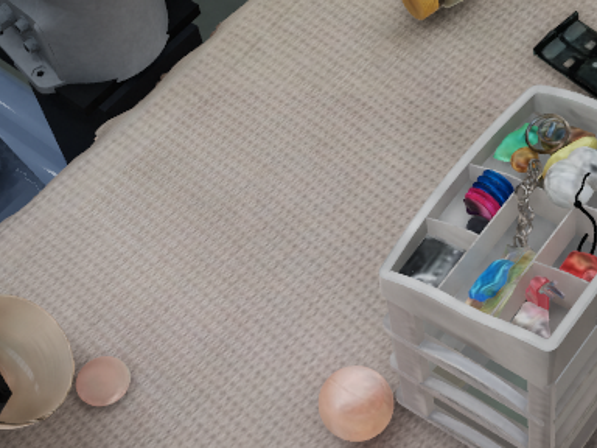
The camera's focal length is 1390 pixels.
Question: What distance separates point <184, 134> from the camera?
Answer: 1.39 m

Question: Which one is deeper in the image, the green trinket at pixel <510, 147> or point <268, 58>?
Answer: Point <268, 58>

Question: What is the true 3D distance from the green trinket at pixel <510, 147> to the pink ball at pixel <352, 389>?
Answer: 0.24 m

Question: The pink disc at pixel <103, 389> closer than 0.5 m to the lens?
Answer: No

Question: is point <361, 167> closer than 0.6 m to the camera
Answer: No

